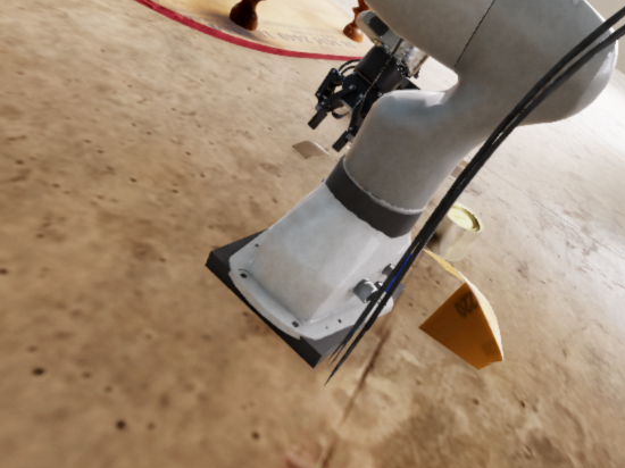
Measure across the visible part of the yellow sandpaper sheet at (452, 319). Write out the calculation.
Physical size ~ 9.4 cm
Edge pixels: (437, 341), (476, 287)
Apparent size = sqrt((476 - 437)**2 + (341 - 287)**2) = 67 px
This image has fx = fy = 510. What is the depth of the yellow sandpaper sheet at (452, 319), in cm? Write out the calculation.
Depth = focal length * physical size / apparent size = 510 * 9.4 / 67 = 71.6 cm
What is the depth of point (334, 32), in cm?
146.5
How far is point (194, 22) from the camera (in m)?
1.025
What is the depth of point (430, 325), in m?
0.667
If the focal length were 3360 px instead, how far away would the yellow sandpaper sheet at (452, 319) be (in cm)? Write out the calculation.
Depth = focal length * physical size / apparent size = 3360 * 9.4 / 67 = 471.4 cm
